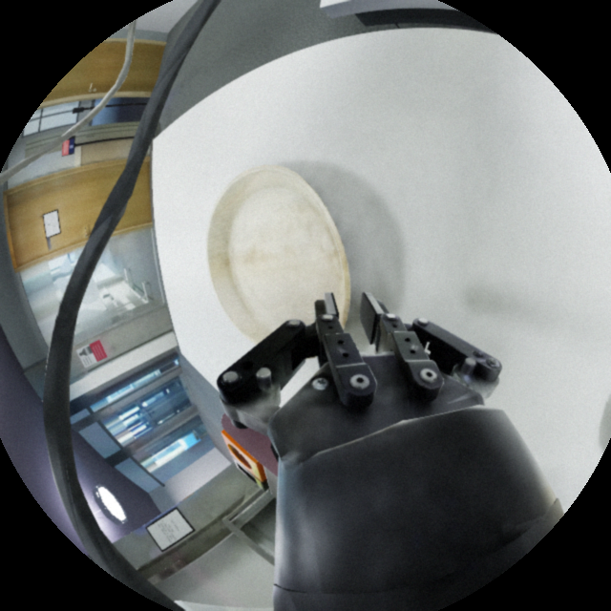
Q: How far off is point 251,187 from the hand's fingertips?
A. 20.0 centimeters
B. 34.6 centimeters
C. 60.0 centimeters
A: A.
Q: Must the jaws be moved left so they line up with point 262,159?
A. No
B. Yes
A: B.
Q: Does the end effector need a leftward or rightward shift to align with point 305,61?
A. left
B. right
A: A.
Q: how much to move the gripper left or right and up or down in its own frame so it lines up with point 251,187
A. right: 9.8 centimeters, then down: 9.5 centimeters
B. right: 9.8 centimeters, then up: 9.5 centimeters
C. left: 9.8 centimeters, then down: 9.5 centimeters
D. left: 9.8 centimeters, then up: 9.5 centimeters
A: D.
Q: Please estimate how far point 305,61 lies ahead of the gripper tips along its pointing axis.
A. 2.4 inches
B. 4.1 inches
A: B.
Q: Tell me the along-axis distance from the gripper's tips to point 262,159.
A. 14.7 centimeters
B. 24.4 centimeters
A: A.
